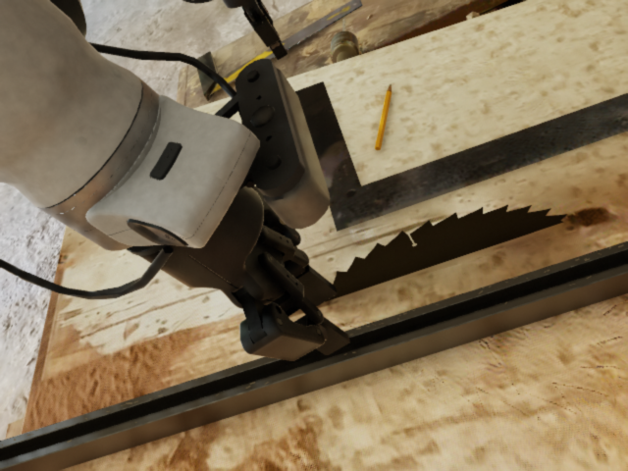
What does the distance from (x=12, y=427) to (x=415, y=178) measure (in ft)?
4.273

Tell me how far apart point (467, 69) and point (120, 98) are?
0.550 meters

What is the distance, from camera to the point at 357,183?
0.692m

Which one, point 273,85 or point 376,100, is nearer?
point 273,85

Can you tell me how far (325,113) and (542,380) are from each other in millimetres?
428

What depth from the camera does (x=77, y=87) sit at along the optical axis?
301 mm

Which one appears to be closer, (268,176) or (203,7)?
(268,176)

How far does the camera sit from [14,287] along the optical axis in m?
1.985

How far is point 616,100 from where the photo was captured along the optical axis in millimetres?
661

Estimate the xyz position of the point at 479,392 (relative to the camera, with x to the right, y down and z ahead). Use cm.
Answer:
(12.8, 12.1, 49.9)

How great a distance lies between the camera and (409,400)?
511mm

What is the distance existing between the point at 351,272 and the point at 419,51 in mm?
383

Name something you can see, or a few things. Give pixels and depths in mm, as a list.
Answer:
- circular saw blade [374,268]: 574 mm
- yellow pencil [386,111]: 754 mm

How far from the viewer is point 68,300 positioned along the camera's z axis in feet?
2.315

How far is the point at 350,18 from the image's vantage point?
3.787ft

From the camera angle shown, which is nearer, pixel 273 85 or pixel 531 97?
pixel 273 85

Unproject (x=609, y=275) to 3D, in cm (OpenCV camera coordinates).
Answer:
(22.9, 3.1, 50.0)

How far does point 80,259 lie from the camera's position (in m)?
0.746
